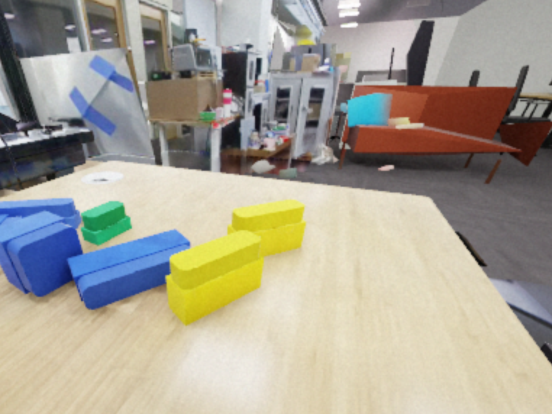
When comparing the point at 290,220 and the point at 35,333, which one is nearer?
the point at 35,333

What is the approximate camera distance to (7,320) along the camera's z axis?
0.174 meters

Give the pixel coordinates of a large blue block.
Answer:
(106, 275)

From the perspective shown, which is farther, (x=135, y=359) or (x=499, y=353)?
(x=499, y=353)

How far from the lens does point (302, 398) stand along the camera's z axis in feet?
0.578

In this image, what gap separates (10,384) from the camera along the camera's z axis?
0.129 metres

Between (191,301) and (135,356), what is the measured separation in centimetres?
6.3

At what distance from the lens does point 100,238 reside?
1.009ft

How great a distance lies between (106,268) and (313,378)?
0.206 m

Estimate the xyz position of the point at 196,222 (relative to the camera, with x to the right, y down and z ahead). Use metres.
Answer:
(-0.131, 0.028, 0.407)

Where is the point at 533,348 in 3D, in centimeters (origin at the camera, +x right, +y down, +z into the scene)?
(20.0, 12.3, 26.9)

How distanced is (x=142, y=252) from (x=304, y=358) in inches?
7.27

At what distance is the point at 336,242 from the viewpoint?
400 mm

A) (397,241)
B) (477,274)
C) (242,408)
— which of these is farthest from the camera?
(397,241)

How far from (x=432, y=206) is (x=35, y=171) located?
2.943 ft

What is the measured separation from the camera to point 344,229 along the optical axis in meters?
0.442

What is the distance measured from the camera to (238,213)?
0.310 m

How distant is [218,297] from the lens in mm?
233
